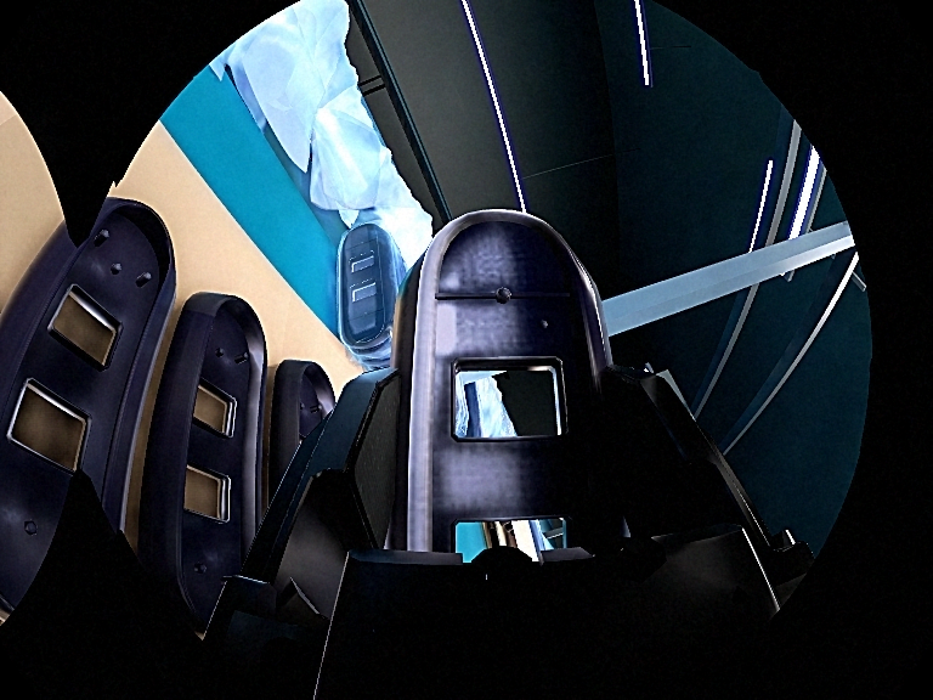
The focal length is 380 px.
Which way must you shift to be aligned with the plastic bag located at (294, 78): left or right? Reply in plain English.
From the hand's current position, the plastic bag located at (294, 78) is to the left.
how far forward must the claw go to be level with the plastic bag located at (294, 78)
Reply in plain English.
Looking down the gripper's axis, the fingertips are behind the plastic bag located at (294, 78) by 28.0 cm.
Does the robot need to move its hand up or down, as its camera sees things, to point at the plastic bag located at (294, 78)? Reply in plain English.
To point straight at the plastic bag located at (294, 78), the robot's hand shifts in its camera picture up.
